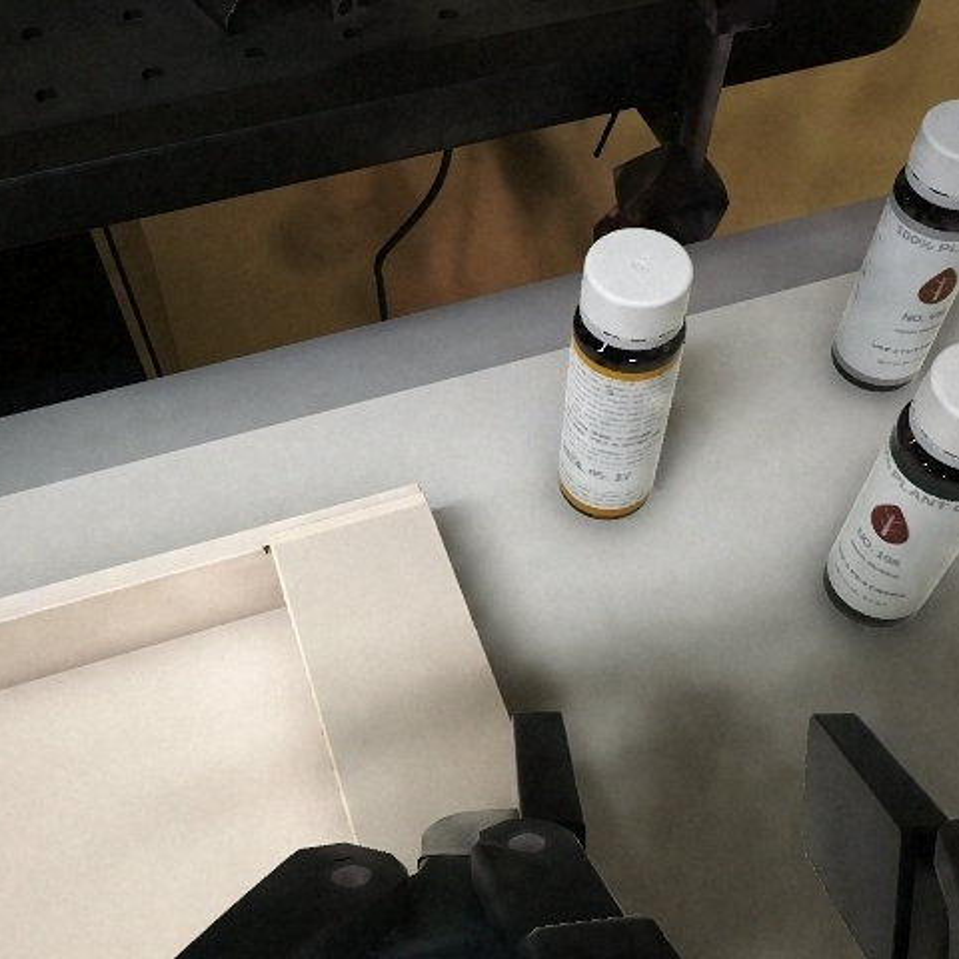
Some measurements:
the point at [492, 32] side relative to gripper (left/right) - Left.
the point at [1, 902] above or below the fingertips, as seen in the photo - Below.
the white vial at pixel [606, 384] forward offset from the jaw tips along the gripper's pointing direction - 82 mm.
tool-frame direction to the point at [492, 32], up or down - Up.
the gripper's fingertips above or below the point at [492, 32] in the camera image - Below.
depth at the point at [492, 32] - 344 mm.
